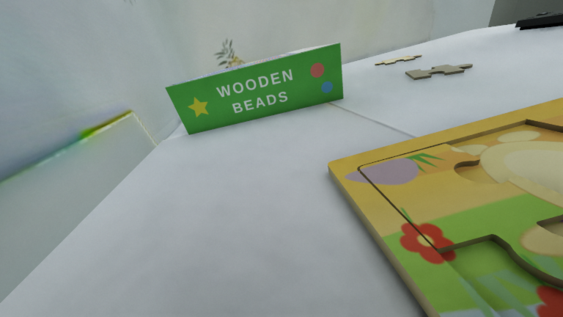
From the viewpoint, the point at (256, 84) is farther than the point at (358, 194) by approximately 0.12 meters.
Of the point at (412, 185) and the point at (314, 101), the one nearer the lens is the point at (412, 185).
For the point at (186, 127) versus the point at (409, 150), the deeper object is the point at (186, 127).
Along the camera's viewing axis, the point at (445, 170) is 0.07 meters out.
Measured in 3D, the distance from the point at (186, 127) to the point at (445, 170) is 0.22 meters.
